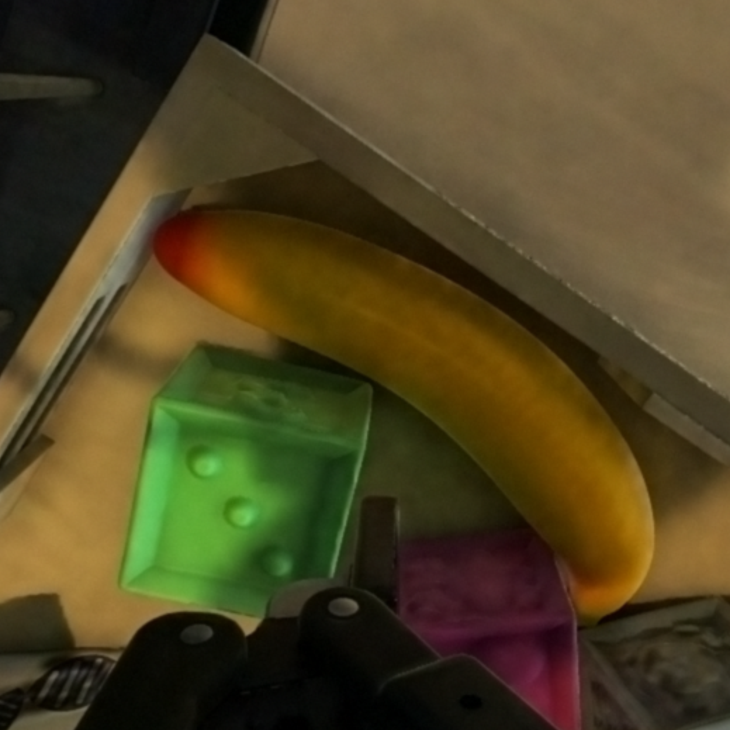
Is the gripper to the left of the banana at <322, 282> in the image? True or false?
false
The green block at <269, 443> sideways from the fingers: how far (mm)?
Should be 67 mm to the left.
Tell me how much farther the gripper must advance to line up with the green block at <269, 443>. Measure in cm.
Estimated 5.4 cm.
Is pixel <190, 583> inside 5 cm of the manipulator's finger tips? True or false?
false
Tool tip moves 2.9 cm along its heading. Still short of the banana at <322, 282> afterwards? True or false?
true
